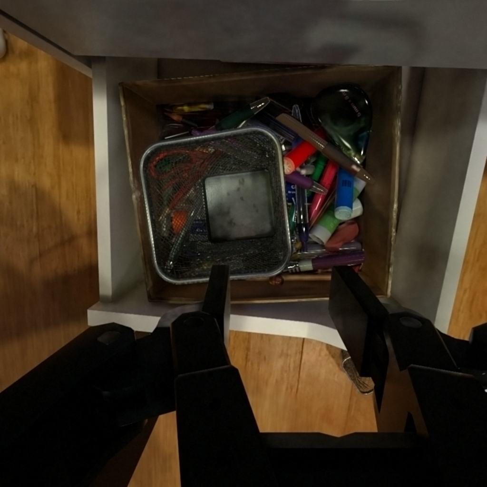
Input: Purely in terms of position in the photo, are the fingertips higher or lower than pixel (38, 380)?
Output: Higher
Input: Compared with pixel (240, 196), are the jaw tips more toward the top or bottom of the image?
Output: Bottom
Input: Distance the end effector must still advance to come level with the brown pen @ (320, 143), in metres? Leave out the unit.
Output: 0.193
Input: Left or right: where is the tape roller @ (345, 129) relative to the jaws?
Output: right
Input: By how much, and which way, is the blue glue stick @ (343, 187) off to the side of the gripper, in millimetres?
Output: right: 79
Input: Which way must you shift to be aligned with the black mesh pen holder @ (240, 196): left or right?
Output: left
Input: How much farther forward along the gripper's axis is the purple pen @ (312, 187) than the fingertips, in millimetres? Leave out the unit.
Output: 192
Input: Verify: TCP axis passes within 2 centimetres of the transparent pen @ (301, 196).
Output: No
